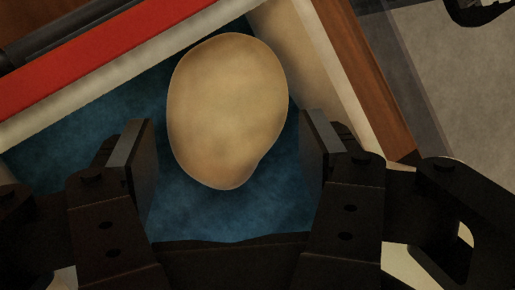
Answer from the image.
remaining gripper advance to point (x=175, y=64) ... 39 millimeters
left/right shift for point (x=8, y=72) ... 72 millimeters to the left
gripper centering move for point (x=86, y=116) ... 49 millimeters to the left / 6 millimeters up
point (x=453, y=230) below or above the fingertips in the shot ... below
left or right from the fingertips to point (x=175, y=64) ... left
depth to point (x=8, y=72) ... 155 millimeters
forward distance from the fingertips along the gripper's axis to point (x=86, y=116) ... 14 millimeters
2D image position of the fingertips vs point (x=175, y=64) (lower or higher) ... lower
